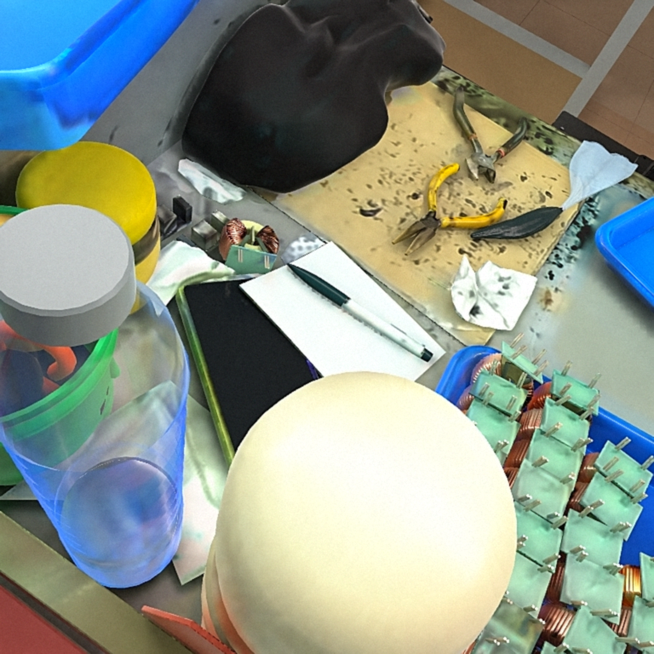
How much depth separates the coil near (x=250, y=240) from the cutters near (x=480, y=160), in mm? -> ~123 millimetres
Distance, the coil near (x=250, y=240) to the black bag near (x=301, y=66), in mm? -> ~145 millimetres
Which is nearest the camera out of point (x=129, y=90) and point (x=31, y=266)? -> Point (x=31, y=266)
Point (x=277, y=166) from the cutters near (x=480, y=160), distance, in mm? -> ~209 millimetres
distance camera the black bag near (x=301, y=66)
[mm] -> ~481 millimetres
